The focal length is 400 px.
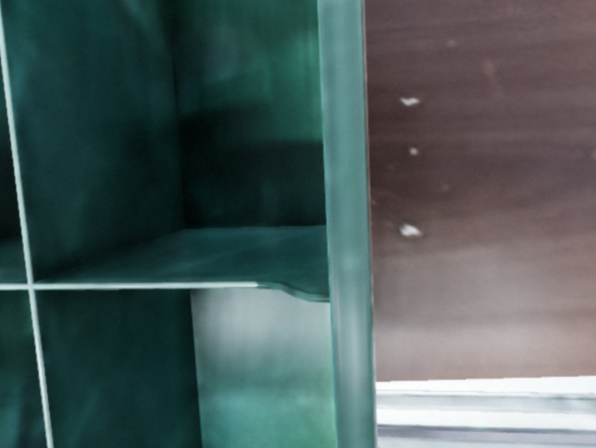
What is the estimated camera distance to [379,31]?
15.4 cm

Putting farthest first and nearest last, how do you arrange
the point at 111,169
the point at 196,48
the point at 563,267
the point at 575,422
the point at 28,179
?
1. the point at 575,422
2. the point at 563,267
3. the point at 196,48
4. the point at 111,169
5. the point at 28,179

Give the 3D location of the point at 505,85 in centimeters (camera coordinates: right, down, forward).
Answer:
(8.2, -5.5, 14.9)

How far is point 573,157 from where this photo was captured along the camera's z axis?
0.490ft

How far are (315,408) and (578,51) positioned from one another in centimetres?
16.6

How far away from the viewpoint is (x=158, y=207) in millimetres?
125

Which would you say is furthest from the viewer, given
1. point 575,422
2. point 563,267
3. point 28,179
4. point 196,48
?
point 575,422

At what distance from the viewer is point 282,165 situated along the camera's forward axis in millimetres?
134

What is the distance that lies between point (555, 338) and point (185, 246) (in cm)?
15.3

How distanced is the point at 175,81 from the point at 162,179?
35 millimetres

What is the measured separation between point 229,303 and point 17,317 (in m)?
0.074

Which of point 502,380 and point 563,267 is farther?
point 502,380

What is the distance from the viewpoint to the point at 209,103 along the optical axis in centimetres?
13.5

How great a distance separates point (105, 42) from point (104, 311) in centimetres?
6.7

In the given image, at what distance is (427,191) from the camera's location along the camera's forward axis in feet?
0.525

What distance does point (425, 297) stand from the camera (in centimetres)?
16.7

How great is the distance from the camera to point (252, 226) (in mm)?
138

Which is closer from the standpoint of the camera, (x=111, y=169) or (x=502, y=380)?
(x=111, y=169)

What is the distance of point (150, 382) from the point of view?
119 mm

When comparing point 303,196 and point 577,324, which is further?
point 577,324

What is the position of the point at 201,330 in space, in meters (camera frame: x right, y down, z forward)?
(-0.035, 0.038, 0.147)

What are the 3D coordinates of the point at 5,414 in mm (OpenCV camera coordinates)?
(-98, 64, 141)

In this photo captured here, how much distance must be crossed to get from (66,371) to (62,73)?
63mm
